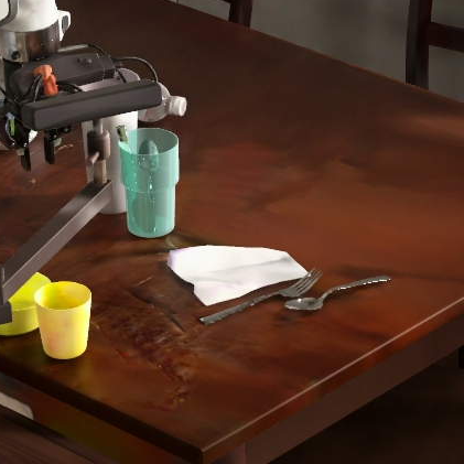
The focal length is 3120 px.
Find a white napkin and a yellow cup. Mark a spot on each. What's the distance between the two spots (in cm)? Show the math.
White napkin: pixel (233, 279), depth: about 433.0 cm
Yellow cup: pixel (62, 335), depth: about 415.0 cm
Gap in the image plane: about 24.8 cm
Depth gap = 433.0 - 415.0 = 18.0 cm
Total distance = sqrt(gap in the image plane^2 + depth gap^2) = sqrt(24.8^2 + 18.0^2) = 30.6 cm
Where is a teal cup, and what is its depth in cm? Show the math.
Position in the image: (148, 173)
Opposite edges: (148, 128), (148, 238)
Span in the image = 238 - 128 = 110 px
Physical span: about 15.7 cm
Distance from the camera = focal length * physical span / span in the image = 3120 * 15.7 / 110 = 445.3 cm
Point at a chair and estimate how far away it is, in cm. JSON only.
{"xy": [422, 25], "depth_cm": 540.0}
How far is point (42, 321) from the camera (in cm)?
415.3
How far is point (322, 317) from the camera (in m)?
4.245
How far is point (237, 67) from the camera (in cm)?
495.1
